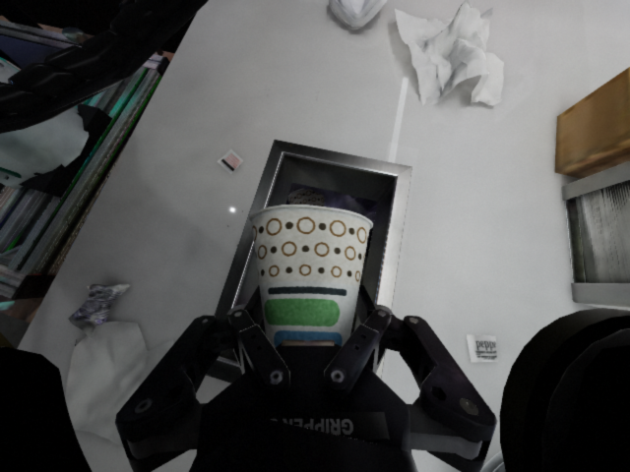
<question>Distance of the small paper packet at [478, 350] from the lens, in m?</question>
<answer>0.187 m</answer>
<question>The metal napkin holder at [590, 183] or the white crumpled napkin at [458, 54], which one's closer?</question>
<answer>the metal napkin holder</answer>
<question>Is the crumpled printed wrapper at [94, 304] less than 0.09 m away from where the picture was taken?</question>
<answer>no</answer>
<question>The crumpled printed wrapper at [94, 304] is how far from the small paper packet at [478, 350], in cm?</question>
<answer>40.2 cm</answer>
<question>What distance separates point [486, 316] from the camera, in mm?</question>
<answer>197 mm</answer>
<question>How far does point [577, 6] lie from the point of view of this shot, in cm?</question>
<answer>29.5 cm</answer>
